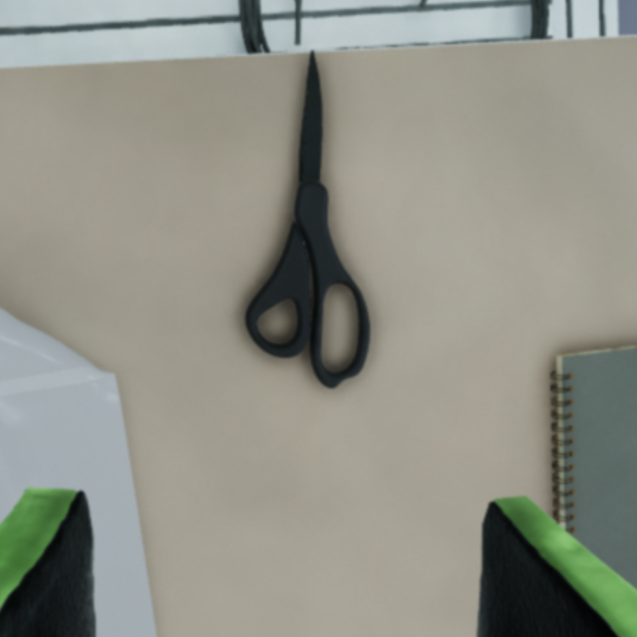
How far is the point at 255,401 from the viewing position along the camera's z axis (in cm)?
35.7

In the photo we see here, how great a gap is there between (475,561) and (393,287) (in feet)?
0.639

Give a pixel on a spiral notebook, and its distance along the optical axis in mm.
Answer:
(630, 502), 412 mm

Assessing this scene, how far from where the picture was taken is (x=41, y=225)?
0.317 meters

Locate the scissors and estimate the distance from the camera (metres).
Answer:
[311, 234], 0.341 metres

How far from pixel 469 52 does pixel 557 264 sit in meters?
0.142

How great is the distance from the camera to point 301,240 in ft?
1.117

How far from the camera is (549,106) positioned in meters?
0.375

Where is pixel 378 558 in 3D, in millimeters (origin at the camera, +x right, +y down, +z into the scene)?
(36, 158, 388)

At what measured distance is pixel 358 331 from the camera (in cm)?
36.0

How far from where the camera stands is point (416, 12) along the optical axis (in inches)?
19.19

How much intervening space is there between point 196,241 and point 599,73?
0.880ft

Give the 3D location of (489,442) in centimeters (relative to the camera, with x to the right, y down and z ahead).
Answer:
(10.8, 8.1, 39.5)

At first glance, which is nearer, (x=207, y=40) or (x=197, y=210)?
(x=197, y=210)

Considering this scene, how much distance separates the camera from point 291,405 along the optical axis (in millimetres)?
362

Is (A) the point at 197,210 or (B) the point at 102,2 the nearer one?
(A) the point at 197,210

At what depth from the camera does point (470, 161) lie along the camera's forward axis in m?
0.368

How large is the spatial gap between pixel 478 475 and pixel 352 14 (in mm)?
368
